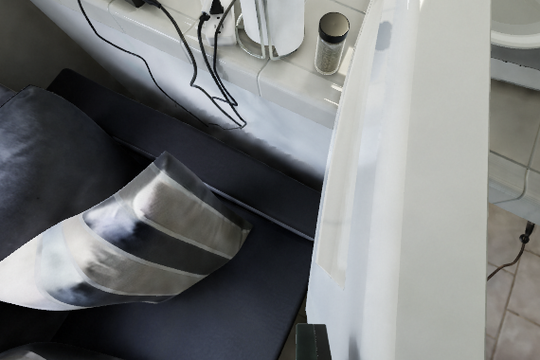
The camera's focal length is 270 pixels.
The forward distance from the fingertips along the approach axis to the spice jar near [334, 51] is 0.295 metres.
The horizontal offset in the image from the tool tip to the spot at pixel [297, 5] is 0.008 metres to the left.
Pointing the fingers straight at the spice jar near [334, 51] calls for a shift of 0.049 metres to the right and 0.250 metres up.
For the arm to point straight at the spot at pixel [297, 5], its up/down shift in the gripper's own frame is 0.312 metres up.
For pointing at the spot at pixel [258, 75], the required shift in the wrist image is up.
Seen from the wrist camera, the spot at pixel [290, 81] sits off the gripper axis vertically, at 0.219 metres up.
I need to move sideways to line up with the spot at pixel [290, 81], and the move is 0.019 metres to the left.
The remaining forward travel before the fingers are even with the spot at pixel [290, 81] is 0.341 metres.
